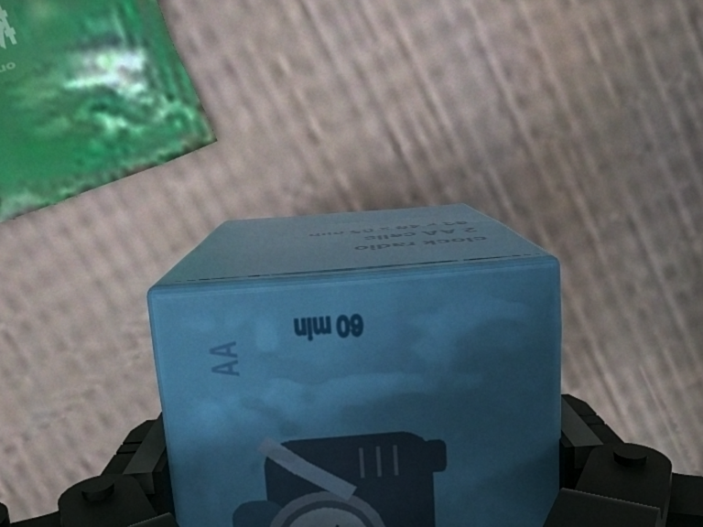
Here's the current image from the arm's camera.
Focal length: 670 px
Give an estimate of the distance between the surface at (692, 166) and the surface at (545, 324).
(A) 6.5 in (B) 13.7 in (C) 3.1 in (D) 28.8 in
A
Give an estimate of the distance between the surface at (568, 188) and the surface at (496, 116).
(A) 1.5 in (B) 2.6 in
A
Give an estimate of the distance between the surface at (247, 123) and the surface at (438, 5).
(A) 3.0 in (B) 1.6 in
A
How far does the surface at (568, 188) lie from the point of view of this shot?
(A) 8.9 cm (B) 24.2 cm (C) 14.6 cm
B
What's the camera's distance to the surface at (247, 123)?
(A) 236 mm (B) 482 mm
A
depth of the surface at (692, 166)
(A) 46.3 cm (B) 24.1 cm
B
